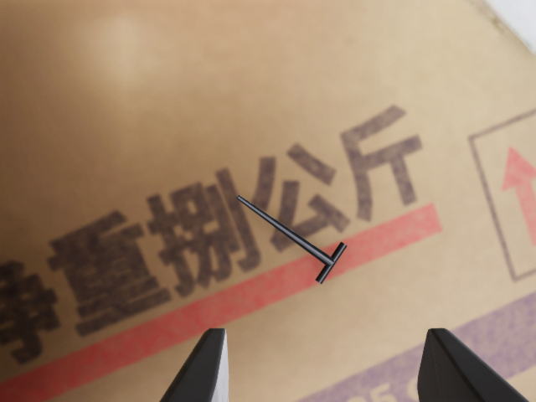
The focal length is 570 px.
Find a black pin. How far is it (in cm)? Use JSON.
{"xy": [330, 261], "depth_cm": 34.5}
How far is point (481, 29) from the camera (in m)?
0.355
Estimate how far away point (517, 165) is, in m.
0.368
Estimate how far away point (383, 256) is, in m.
0.357
